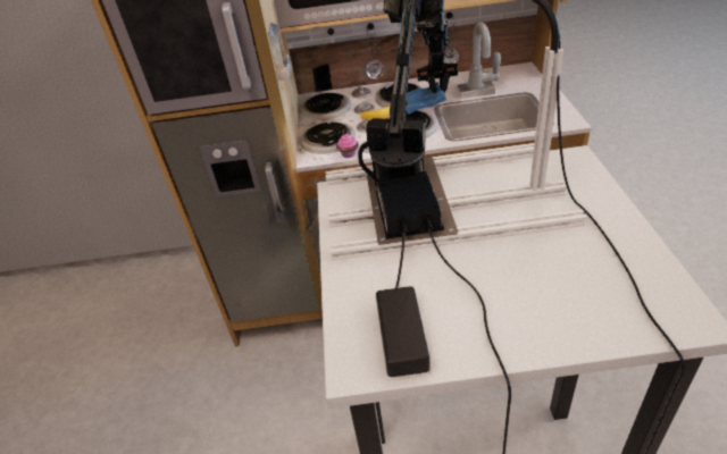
Seen from the camera, the tap spout seen at (486, 39) lies at a depth of 127 cm.
As far as I can tell, the surface at (149, 43) is 103 cm from the camera.
The straight-line distance between the surface at (138, 321) and the power supply seen at (404, 346) is 132 cm.
Measured from the camera, the surface at (446, 75) is 131 cm away.
The blue cloth seen at (428, 98) appears at a camera distance of 135 cm.
Looking at the gray fridge door seen at (215, 182) and the power supply seen at (404, 346), the camera sits closer to the power supply.
For the surface at (152, 65) versus the surface at (7, 392), closer to the camera is the surface at (152, 65).
